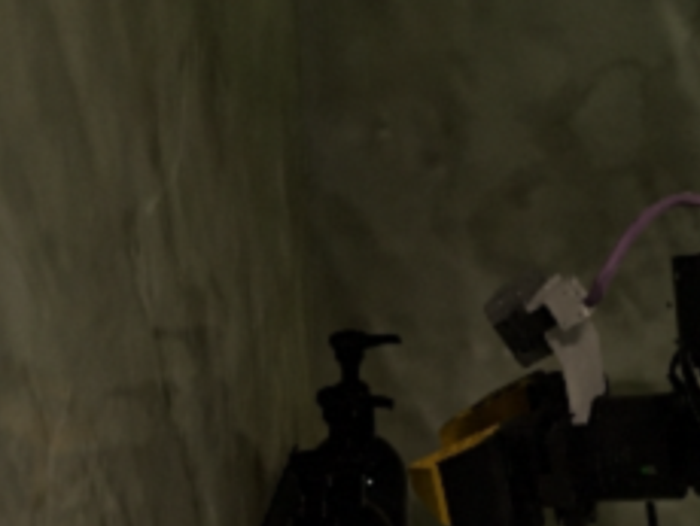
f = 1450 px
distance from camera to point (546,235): 38.0 inches
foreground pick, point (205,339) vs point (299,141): point (205,339)
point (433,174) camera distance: 37.9 inches
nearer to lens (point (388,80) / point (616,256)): point (616,256)
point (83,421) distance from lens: 20.4 inches
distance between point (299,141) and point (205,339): 10.8 inches
